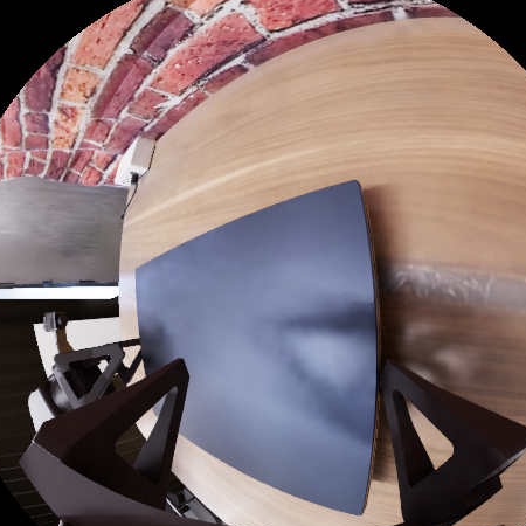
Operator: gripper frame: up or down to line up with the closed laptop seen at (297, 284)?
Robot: up
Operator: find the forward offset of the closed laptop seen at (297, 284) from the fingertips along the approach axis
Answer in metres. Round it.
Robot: 0.04
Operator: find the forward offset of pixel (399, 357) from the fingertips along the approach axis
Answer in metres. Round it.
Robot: 0.02
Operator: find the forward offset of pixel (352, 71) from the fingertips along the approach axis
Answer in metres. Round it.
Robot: 0.12
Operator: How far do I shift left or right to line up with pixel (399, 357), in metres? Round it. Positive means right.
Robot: +0.07
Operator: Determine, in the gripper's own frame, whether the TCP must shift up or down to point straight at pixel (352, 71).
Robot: up
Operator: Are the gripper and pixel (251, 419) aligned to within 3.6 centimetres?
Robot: no
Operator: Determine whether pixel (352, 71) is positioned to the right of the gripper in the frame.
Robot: yes
